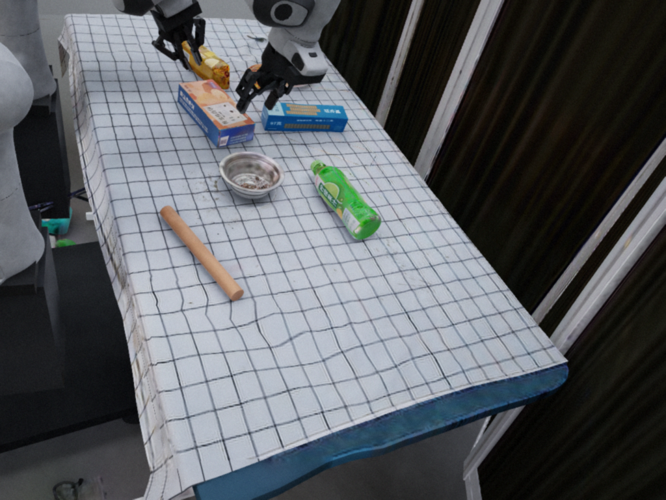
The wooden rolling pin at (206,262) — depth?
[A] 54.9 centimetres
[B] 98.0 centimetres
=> [B] 98.0 centimetres
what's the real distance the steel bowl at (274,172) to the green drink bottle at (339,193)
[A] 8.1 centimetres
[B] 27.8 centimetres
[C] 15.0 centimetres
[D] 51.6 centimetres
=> [C] 15.0 centimetres
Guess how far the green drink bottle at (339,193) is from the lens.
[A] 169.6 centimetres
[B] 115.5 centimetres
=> [B] 115.5 centimetres
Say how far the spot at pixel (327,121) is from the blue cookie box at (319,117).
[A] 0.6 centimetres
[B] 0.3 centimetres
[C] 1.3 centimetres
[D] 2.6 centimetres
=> [D] 2.6 centimetres
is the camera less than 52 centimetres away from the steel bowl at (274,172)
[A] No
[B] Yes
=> [A] No
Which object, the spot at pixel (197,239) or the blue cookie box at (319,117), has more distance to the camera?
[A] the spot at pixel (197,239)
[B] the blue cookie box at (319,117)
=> [B] the blue cookie box at (319,117)
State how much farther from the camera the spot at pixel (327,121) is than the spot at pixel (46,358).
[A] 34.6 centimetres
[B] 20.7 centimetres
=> [A] 34.6 centimetres
